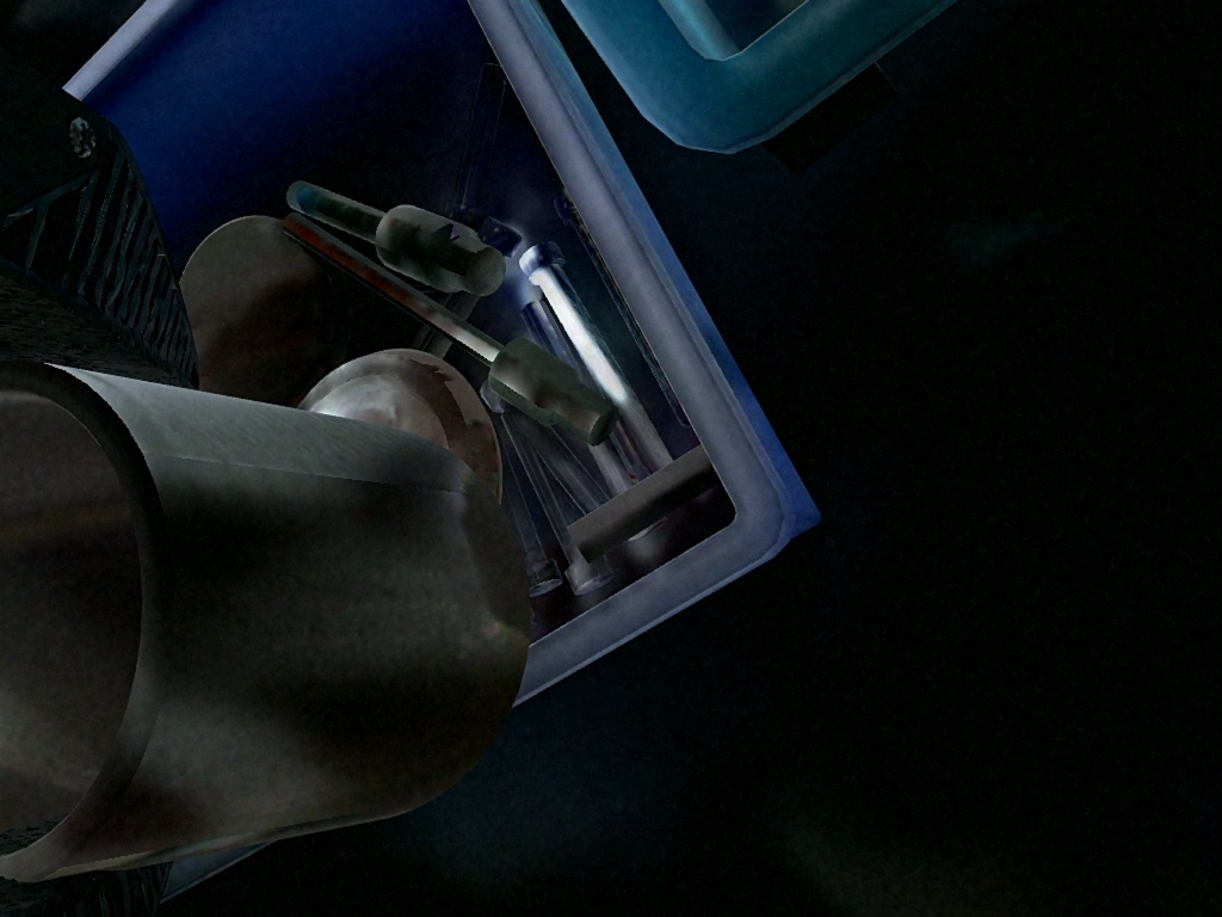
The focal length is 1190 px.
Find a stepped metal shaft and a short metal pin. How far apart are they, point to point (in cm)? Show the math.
Stepped metal shaft: at (458, 256), depth ≈ 29.2 cm
Short metal pin: at (621, 517), depth ≈ 27.0 cm
Offset in the image plane ≈ 7.5 cm
Depth offset = 29.2 - 27.0 = 2.2 cm
Distance = √(offset in the image plane² + depth offset²) = √(7.5² + 2.2²) = 7.8 cm
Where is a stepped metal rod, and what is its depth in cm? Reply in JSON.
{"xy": [538, 374], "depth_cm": 28.1}
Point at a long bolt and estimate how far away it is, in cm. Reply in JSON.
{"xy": [613, 388], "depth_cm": 29.3}
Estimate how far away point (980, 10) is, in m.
0.269
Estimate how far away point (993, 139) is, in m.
0.264
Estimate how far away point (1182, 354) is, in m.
0.240
